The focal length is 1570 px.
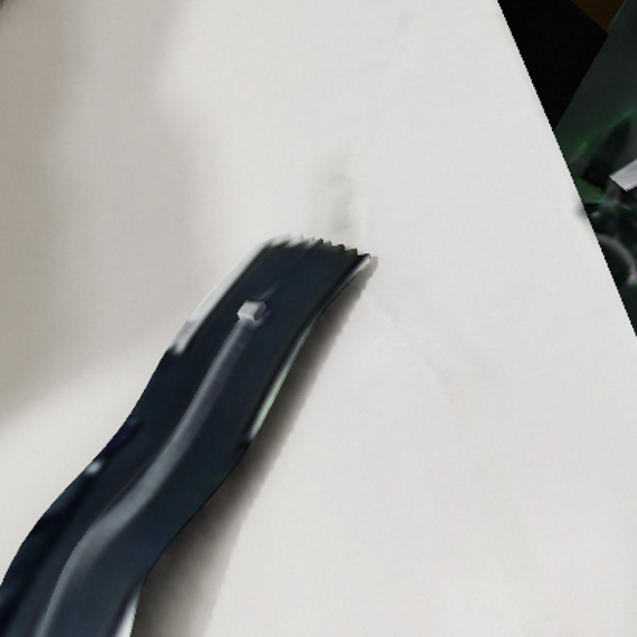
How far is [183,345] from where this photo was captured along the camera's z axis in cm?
32.8

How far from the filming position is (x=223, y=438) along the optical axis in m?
0.303

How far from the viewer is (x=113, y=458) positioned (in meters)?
0.311

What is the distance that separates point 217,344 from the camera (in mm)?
323

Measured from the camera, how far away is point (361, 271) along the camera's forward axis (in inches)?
12.70

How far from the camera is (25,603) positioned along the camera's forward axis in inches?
11.37
